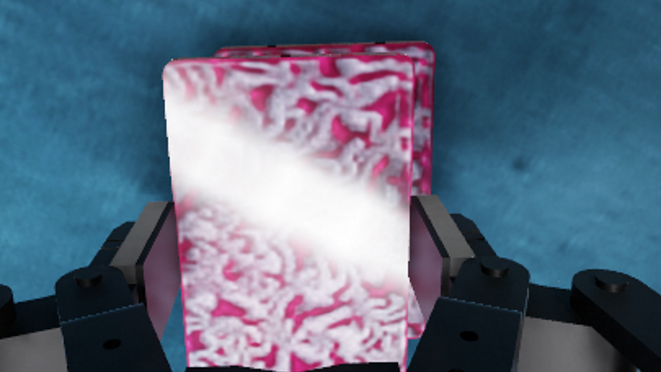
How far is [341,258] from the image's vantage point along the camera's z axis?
0.519 feet

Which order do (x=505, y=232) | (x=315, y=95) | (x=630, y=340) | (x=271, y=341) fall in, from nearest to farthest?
(x=630, y=340)
(x=315, y=95)
(x=271, y=341)
(x=505, y=232)

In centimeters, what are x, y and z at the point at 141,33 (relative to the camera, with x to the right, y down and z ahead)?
(-5.1, -4.1, 16.0)

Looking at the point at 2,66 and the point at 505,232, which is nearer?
the point at 2,66

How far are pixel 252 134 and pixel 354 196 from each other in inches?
1.16

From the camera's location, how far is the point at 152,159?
172 mm

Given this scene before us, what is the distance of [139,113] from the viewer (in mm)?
167

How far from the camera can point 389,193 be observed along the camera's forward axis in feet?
0.501

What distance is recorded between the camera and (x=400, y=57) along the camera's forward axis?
141 millimetres

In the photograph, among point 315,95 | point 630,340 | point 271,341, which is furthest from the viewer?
point 271,341

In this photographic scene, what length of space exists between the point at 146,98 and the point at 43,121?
0.097ft

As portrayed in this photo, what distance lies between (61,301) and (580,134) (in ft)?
0.461

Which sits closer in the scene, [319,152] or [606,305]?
[606,305]

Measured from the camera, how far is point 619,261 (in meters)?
0.191

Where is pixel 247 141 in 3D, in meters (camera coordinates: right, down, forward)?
(-0.020, -0.011, 0.146)

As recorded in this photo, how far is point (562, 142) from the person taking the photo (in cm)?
17.7

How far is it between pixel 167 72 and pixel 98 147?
1.74 inches

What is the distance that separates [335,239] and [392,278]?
0.73 inches

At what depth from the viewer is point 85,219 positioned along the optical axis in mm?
177

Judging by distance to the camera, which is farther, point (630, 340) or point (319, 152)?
point (319, 152)

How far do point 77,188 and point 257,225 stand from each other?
0.059m

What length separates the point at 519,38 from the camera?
0.545 feet

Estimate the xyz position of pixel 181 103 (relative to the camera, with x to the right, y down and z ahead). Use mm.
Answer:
(-35, -19, 142)
